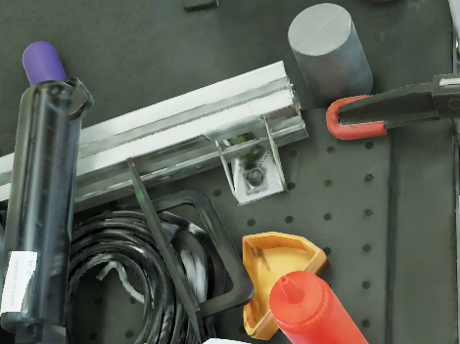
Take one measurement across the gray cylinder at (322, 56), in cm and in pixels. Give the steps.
True size ≈ 4.3 cm
Opposite edges: (299, 65), (361, 43)
Size in the image = √((361 - 299)² + (65 - 43)²) = 66 px
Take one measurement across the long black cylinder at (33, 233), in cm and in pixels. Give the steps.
True size ≈ 4.2 cm
Opposite edges: (5, 231), (71, 238)
Size in the image = √((71 - 5)² + (238 - 231)²) = 66 px
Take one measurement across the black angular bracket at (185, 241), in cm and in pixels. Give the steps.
True size ≈ 4.4 cm
Opposite edges: (160, 253), (223, 225)
Size in the image = √((223 - 160)² + (253 - 225)²) = 69 px
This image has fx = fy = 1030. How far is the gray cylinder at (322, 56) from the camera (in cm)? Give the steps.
Distance = focal length × true size / size in the image = 1030 × 4.3 / 66 = 67.1 cm
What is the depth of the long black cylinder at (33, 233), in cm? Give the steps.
Distance = focal length × true size / size in the image = 1030 × 4.2 / 66 = 65.5 cm
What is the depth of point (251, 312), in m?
0.629
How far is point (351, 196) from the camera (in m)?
0.665
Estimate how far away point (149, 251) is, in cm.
67.0
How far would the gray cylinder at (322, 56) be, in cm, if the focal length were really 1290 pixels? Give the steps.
Distance = focal length × true size / size in the image = 1290 × 4.3 / 66 = 84.0 cm
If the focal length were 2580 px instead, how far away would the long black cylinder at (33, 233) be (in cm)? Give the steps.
Distance = focal length × true size / size in the image = 2580 × 4.2 / 66 = 164.2 cm
